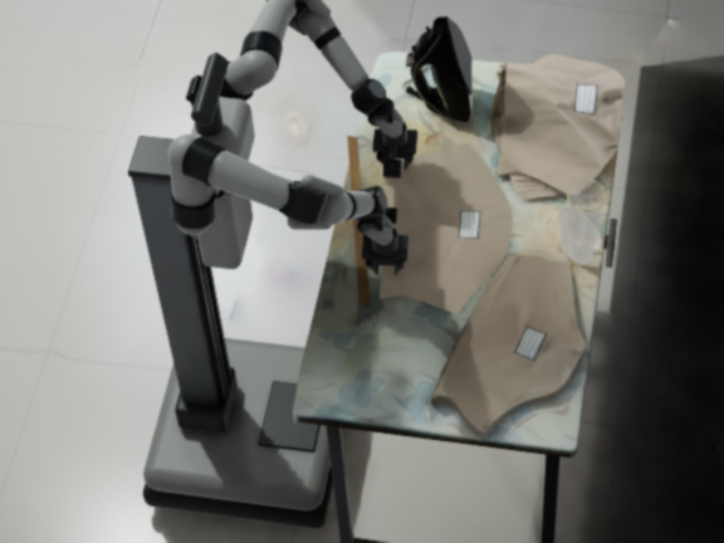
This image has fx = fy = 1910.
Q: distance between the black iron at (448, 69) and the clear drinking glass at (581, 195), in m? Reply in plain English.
Roughly 0.43 m.
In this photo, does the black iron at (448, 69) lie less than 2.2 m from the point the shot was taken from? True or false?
false
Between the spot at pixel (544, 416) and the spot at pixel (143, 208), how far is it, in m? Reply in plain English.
Just about 1.01 m.
